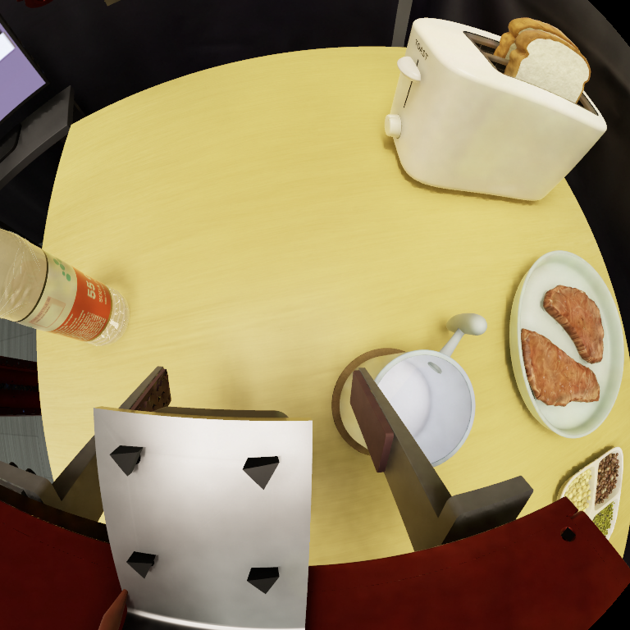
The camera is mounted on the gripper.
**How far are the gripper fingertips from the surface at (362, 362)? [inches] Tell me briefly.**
The surface at (362, 362) sits 5.5 inches from the gripper's fingertips.

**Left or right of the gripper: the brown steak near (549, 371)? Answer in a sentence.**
To line up with the brown steak near (549, 371), the gripper must shift right.

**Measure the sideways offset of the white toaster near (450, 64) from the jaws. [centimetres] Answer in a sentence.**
The side offset from the fingertips to the white toaster near (450, 64) works out to 14.2 centimetres to the right.

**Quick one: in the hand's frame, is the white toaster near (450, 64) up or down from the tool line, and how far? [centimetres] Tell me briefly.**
Shift 22.1 centimetres up.

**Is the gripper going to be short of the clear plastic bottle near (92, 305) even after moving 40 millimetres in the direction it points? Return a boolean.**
true

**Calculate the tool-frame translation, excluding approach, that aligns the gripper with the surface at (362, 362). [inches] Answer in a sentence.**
Move the gripper 3.3 inches to the right and 1.4 inches down.

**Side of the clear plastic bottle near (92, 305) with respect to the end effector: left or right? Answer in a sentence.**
The side of the gripper that the clear plastic bottle near (92, 305) is on is the left.

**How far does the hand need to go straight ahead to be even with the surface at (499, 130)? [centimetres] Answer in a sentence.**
The surface at (499, 130) lies ahead of the gripper tips, along the gripper axis, by 8.5 centimetres.

